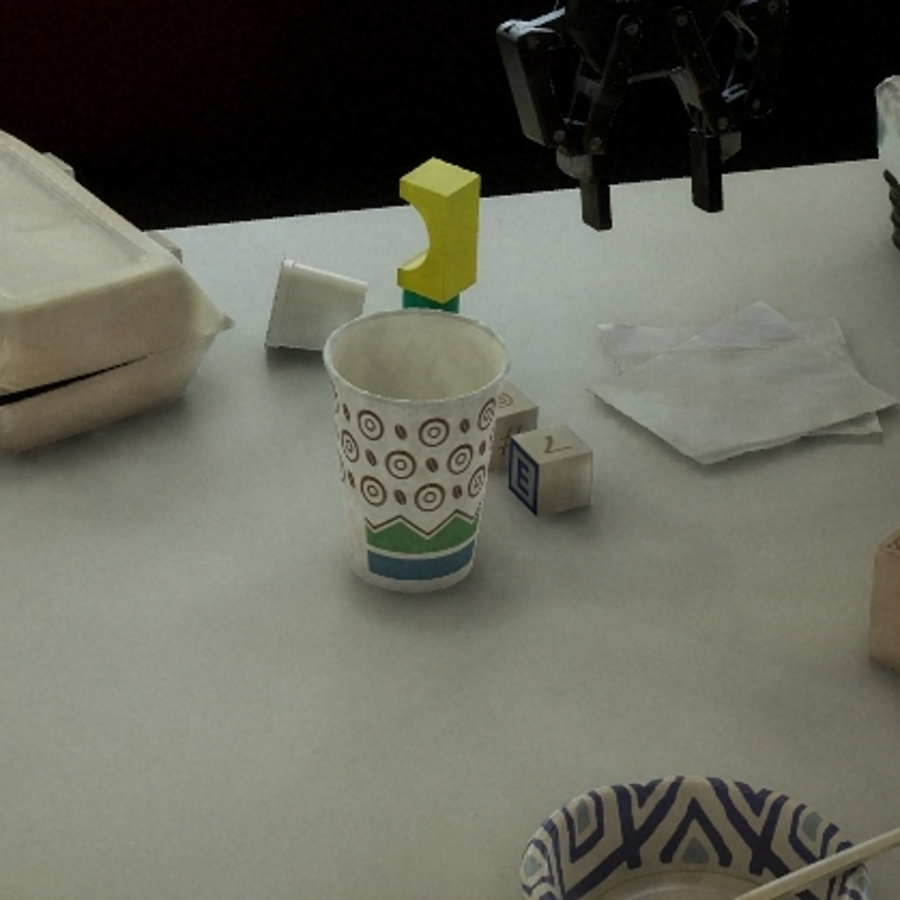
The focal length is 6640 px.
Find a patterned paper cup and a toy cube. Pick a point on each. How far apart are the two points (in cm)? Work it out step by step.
Patterned paper cup: pixel (396, 417), depth ≈ 309.3 cm
Toy cube: pixel (555, 482), depth ≈ 320.7 cm
Offset across the image ≈ 8.8 cm
Depth offset = 320.7 - 309.3 = 11.4 cm
Total distance = √(offset across the image² + depth offset²) = √(8.8² + 11.4²) = 14.4 cm
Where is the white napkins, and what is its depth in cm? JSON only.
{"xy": [782, 392], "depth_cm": 331.2}
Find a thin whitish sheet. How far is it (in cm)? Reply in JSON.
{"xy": [621, 338], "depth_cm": 335.6}
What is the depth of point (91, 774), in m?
3.019
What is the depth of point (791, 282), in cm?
341.5
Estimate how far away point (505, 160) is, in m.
4.056
